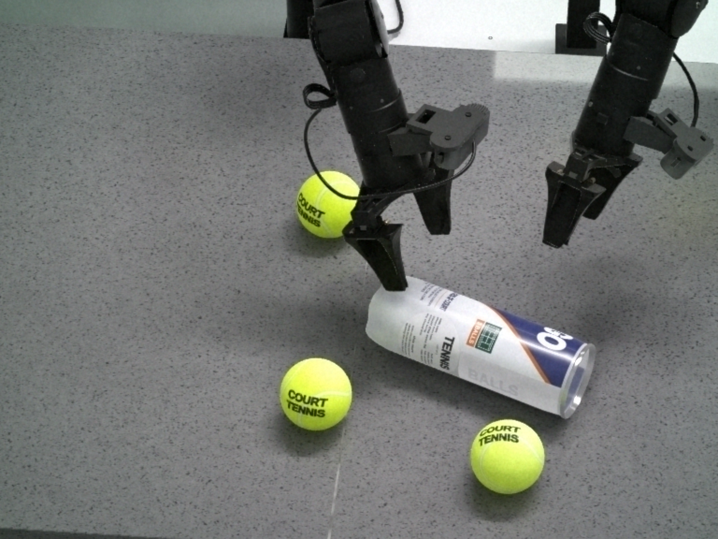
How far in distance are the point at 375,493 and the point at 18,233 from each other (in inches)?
19.23

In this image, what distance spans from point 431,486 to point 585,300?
0.27 metres

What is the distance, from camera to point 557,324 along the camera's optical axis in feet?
6.94

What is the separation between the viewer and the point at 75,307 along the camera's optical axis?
2144 mm

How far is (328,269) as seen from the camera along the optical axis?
7.109 feet

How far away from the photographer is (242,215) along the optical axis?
7.273 ft

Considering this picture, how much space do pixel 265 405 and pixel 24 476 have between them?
23.6 cm

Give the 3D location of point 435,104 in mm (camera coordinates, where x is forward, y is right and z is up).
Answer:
(2313, 82, 177)

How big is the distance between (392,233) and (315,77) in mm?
430

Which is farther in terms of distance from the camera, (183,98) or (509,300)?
(183,98)

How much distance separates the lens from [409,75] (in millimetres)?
2343

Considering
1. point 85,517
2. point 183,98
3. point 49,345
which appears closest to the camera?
point 85,517

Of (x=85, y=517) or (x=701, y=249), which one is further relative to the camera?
(x=701, y=249)

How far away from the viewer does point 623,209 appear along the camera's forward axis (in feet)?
7.25

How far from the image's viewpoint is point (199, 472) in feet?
6.60

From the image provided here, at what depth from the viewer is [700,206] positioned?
7.249 ft

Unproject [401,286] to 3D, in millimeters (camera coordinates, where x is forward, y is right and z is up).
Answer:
(2008, 40, -16)
